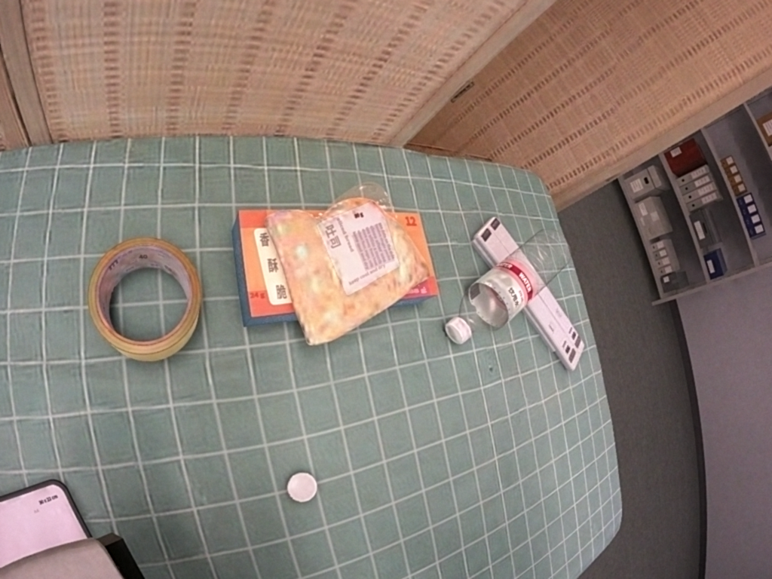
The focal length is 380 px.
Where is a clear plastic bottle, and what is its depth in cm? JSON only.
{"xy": [489, 293], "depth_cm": 43.0}
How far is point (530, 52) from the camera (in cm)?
66.8
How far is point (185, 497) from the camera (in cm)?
26.6
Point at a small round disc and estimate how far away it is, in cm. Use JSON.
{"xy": [300, 482], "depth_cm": 31.5}
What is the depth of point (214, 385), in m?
0.31
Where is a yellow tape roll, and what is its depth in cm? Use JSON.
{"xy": [101, 292], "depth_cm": 24.5}
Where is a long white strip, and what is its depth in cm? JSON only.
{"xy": [557, 327], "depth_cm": 54.5}
